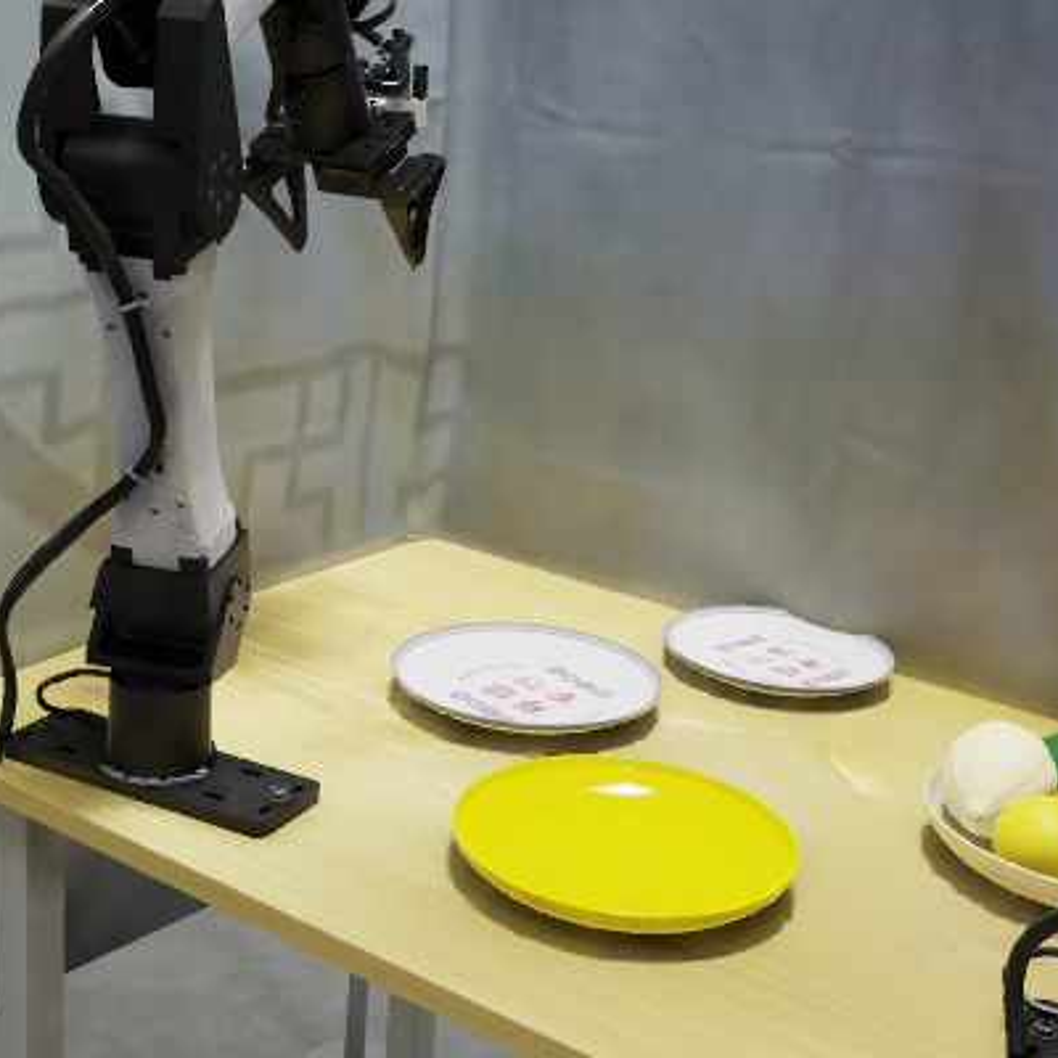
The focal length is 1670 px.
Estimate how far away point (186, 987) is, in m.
2.136
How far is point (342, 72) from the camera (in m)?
1.094
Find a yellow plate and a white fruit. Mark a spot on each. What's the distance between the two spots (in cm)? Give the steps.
Yellow plate: pixel (562, 808), depth ≈ 103.3 cm
White fruit: pixel (972, 768), depth ≈ 100.7 cm
Gap across the image ≈ 24.7 cm
Depth gap = 103.3 - 100.7 = 2.6 cm
Total distance = √(gap across the image² + depth gap²) = √(24.7² + 2.6²) = 24.8 cm
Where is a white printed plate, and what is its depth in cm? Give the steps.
Location: (839, 665)
Edges: (664, 632), (893, 670)
Size in the image = √((893 - 664)² + (670 - 632)²) = 232 px
True size ≈ 17.8 cm
Distance from the camera = focal length × true size / size in the image = 1670 × 17.8 / 232 = 128.1 cm
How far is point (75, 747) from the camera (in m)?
1.046
